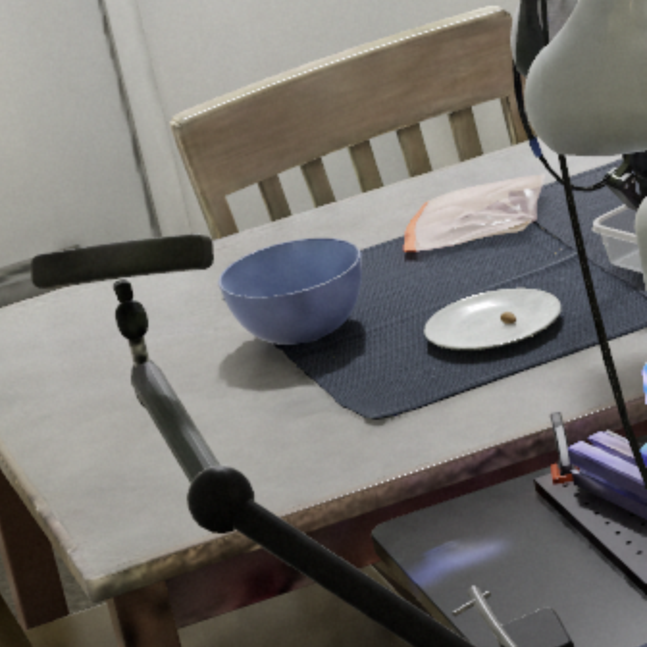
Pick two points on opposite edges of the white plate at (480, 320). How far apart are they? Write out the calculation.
Physical span ≈ 13.9 cm
Edges: (424, 333), (560, 305)
Span in pixels = √((560 - 424)² + (333 - 305)²) = 139 px
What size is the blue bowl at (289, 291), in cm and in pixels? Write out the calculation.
Physical span ≈ 14.1 cm
Edges: (221, 291), (360, 291)
Span in pixels = 360 - 221 = 139 px
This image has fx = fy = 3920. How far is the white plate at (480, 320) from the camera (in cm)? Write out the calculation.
Distance from the camera = focal length · physical span / span in pixels = 3920 · 13.9 / 139 = 392.0 cm
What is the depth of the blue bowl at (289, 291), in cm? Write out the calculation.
Distance from the camera = focal length · physical span / span in pixels = 3920 · 14.1 / 139 = 397.6 cm
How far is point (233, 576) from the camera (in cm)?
370.7
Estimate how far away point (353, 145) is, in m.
4.485
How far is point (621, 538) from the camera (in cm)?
347.8
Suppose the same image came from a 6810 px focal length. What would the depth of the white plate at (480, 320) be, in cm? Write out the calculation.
Distance from the camera = focal length · physical span / span in pixels = 6810 · 13.9 / 139 = 681.0 cm
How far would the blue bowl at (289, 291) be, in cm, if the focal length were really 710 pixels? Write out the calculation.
Distance from the camera = focal length · physical span / span in pixels = 710 · 14.1 / 139 = 72.0 cm
